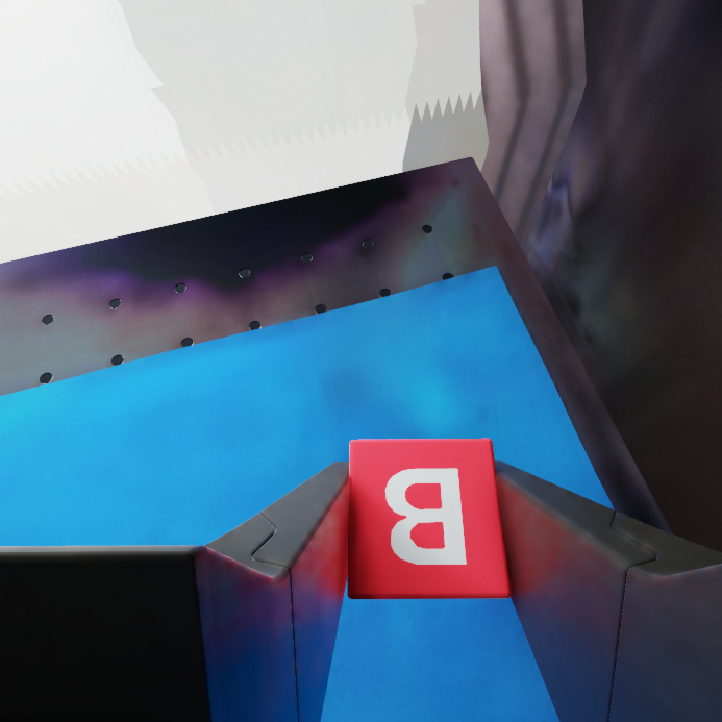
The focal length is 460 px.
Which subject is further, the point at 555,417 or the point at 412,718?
the point at 555,417

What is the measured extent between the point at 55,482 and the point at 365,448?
143mm

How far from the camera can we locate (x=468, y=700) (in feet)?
0.46

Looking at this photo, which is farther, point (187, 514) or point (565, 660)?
point (187, 514)

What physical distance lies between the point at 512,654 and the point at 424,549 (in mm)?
89

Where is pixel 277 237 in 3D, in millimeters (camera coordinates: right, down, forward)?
(-40, -61, 225)

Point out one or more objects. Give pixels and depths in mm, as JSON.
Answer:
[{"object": "red cube", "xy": [399, 551], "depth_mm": 86}]

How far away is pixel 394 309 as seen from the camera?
7.91 inches

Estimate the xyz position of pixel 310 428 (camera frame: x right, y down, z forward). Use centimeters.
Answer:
(-1.9, 2.6, 17.9)

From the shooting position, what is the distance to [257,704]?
45 mm

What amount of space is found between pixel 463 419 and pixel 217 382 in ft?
0.33

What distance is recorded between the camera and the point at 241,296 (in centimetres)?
21.1

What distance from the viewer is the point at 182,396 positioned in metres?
0.19

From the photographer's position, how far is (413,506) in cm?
8.9

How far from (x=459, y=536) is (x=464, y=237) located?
0.17 metres

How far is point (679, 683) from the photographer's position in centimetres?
4.5

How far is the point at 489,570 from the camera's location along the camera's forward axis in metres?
0.08
